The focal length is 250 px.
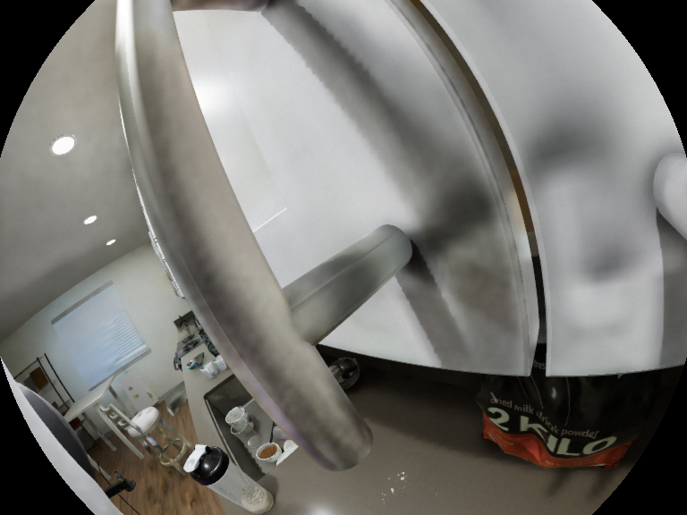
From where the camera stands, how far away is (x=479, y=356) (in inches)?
1.89

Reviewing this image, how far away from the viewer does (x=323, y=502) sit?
12.83 inches

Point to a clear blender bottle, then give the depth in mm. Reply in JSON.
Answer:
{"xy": [238, 490], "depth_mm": 299}

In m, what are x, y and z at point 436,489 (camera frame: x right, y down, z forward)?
(0.166, 0.413, 0.276)

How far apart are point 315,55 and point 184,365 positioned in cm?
203.6

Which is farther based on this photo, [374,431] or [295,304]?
[374,431]

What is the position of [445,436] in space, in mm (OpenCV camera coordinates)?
(211, 369, 382)

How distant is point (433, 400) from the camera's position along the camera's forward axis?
1.627 feet

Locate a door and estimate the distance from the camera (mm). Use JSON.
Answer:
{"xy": [290, 165], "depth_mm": 62}

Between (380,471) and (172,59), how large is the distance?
58.7cm

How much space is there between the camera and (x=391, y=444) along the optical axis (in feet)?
1.39

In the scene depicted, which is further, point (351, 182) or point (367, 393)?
point (367, 393)

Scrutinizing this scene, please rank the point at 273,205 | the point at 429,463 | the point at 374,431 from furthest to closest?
the point at 374,431, the point at 429,463, the point at 273,205

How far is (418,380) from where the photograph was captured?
585 mm

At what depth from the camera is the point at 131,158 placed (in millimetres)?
21

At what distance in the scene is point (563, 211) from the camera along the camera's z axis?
2.6cm

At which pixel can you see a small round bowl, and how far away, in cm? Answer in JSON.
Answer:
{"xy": [272, 454], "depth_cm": 67.6}

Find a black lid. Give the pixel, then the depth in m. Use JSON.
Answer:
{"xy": [203, 460], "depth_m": 0.297}

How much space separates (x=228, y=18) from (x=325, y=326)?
0.10 metres

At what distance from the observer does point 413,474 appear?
33.0 centimetres

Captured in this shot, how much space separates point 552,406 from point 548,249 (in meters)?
0.32
